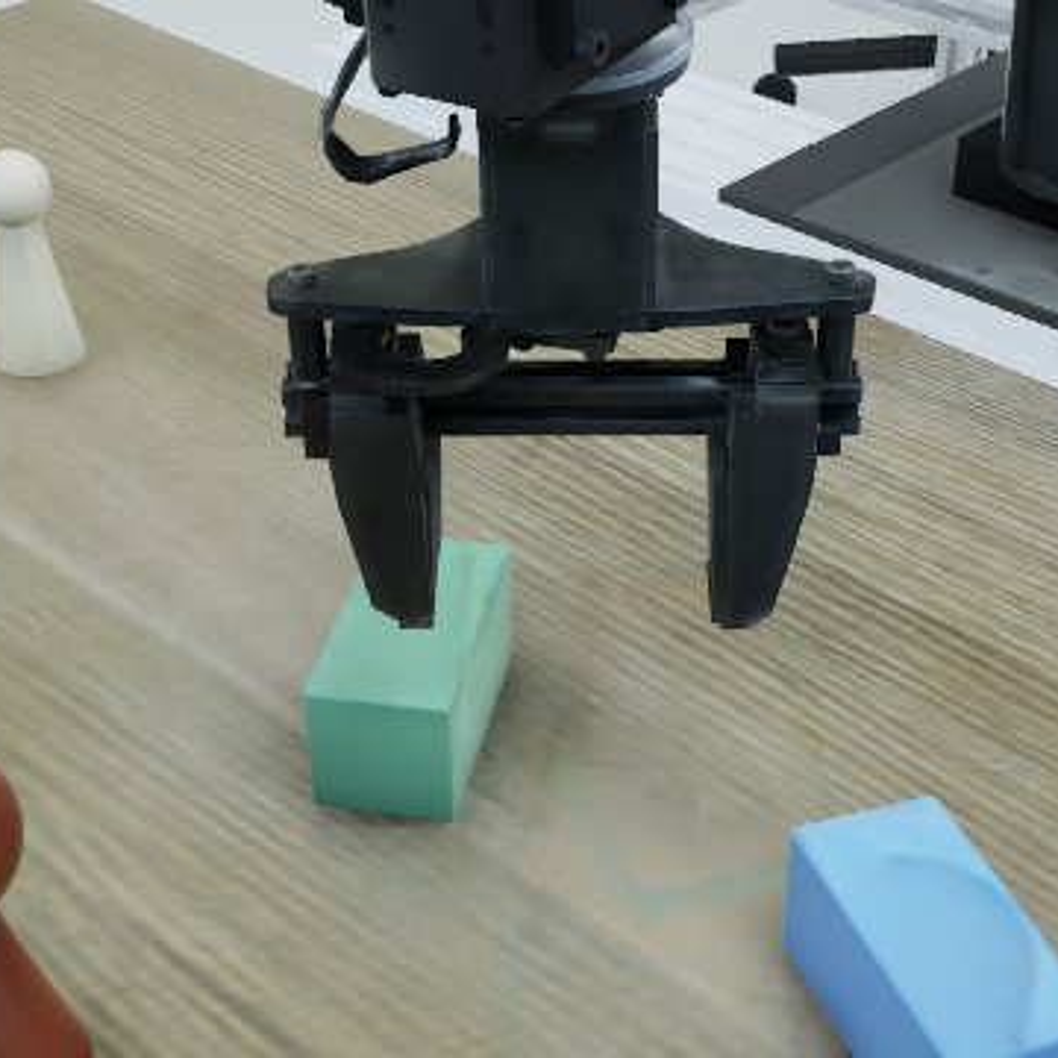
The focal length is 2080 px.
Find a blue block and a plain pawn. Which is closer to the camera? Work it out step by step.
Blue block: at (924, 944), depth: about 34.6 cm
Plain pawn: at (30, 342), depth: about 55.8 cm
Comparison: 34.6 < 55.8
Closer: blue block
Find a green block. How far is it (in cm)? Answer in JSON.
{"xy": [360, 724], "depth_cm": 40.4}
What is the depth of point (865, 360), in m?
0.570
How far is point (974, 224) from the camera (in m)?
0.641
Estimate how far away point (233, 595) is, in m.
0.480
